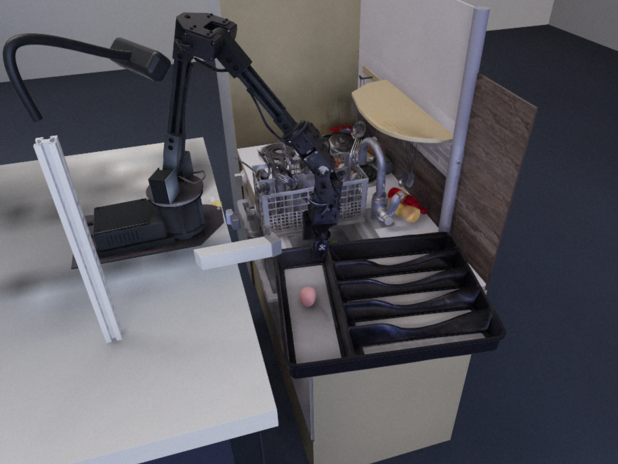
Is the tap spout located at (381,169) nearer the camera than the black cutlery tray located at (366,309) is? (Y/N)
N.
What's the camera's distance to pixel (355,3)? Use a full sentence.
Pixel (355,3) appears at a camera distance of 137.4 centimetres.
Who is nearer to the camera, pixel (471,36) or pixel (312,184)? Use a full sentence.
In this photo, of pixel (471,36) and pixel (312,184), the one closer to the camera is pixel (471,36).
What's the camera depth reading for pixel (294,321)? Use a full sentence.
The z-distance from the camera to pixel (294,321) is 94.1 centimetres.
